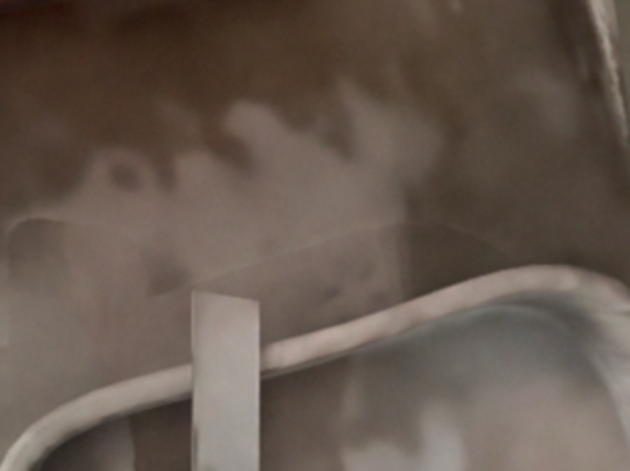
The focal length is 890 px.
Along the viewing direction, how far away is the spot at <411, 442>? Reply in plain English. Around 27.2 centimetres.
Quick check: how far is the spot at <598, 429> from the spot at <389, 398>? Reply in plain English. 6.9 centimetres
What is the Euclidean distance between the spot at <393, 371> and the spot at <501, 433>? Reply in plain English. Close to 3.8 centimetres.
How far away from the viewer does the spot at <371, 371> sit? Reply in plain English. Depth: 26.9 centimetres.
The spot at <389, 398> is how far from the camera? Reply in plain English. Looks like 27.1 centimetres.
